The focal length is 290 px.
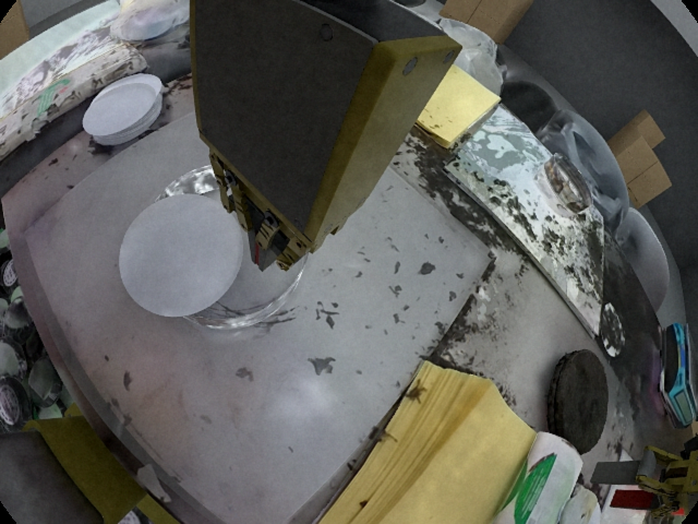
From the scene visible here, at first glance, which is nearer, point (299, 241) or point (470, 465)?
point (299, 241)

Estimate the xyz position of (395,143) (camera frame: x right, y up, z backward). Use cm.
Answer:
(1.7, 4.3, -10.0)

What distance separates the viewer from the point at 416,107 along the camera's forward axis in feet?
0.272

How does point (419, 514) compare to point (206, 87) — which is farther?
point (419, 514)

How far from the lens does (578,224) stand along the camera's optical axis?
0.612 metres

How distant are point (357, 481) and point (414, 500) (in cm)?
7.0

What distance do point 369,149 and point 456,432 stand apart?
1.026ft

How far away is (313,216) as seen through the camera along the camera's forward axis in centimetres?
10.9

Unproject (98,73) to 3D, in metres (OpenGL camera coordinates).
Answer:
(-0.447, 0.336, -0.303)

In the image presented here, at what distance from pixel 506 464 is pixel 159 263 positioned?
492 mm

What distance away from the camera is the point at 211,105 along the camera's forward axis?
0.105 metres

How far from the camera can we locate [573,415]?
13.48 inches

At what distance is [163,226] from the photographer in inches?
10.15

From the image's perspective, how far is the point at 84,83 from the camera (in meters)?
0.291

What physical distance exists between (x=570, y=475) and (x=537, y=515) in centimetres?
10.2

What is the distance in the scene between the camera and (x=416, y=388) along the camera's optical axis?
31.9 centimetres

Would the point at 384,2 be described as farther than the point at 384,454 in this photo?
No
